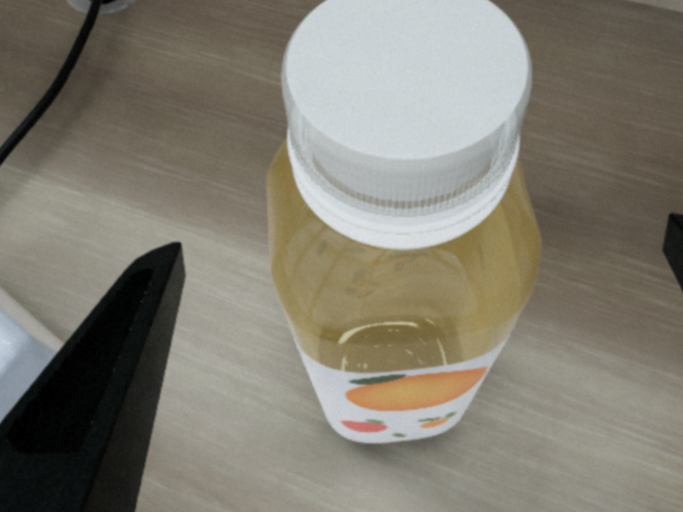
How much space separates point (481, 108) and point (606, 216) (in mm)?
221

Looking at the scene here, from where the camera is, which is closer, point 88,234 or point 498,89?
point 498,89

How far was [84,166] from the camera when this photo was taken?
0.314 m

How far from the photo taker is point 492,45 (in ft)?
0.305

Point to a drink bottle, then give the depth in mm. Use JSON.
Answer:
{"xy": [411, 282], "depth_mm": 112}

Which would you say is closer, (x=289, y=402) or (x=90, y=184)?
(x=289, y=402)

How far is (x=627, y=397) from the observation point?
243mm

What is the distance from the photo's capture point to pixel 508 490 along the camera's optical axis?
230 millimetres

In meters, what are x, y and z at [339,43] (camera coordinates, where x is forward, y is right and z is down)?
(0.095, 0.000, -0.034)

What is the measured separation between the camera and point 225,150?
1.027 ft

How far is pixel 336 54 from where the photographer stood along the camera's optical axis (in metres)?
0.094

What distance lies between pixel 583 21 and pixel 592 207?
12.4cm

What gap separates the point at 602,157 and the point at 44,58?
12.34 inches

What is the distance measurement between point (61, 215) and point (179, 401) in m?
0.118

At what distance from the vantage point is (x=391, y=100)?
0.089 m

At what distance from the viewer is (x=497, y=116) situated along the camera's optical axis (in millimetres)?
87

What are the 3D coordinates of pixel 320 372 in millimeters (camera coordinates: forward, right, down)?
(151, -5, 30)

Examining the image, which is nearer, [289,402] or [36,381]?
[36,381]
